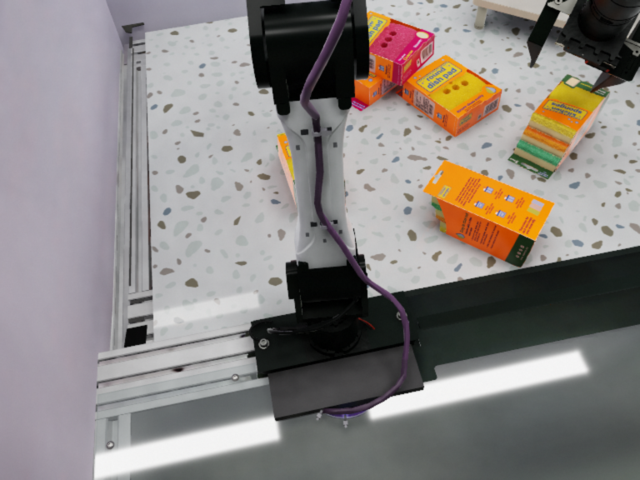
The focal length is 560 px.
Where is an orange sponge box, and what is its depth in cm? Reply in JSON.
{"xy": [467, 196], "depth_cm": 76.0}
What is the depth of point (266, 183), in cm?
88.5
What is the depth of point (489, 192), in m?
0.762
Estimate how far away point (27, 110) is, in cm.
63.3
